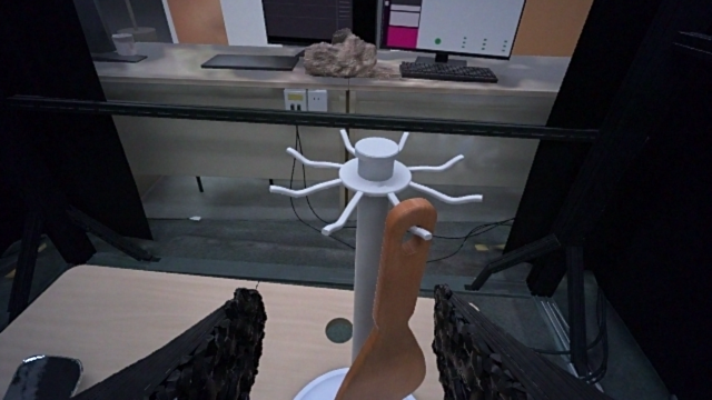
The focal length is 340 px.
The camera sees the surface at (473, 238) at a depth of 168.2cm.
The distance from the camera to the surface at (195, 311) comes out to 59.4cm.
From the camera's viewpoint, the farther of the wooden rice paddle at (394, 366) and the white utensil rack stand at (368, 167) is the wooden rice paddle.
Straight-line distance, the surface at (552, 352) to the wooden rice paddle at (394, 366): 120.7cm.
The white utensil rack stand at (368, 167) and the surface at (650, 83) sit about 106.9cm from each other.
